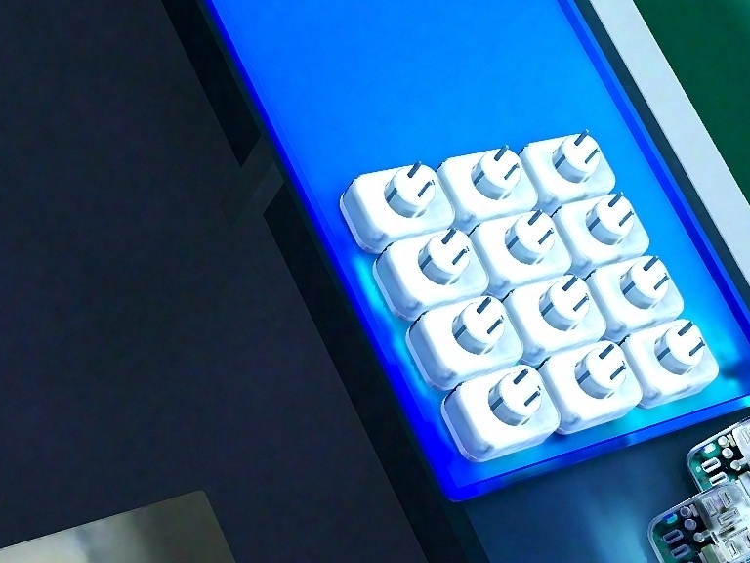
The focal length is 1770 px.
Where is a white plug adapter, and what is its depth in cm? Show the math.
Location: (390, 213)
Edges: (346, 222), (443, 188)
Size in the image = √((443 - 346)² + (222 - 188)²) = 103 px
True size ≈ 8.4 cm
Distance from the camera = focal length × true size / size in the image = 1770 × 8.4 / 103 = 144.3 cm
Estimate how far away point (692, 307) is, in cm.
151.7
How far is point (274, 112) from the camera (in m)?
1.420
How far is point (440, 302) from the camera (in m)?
1.364
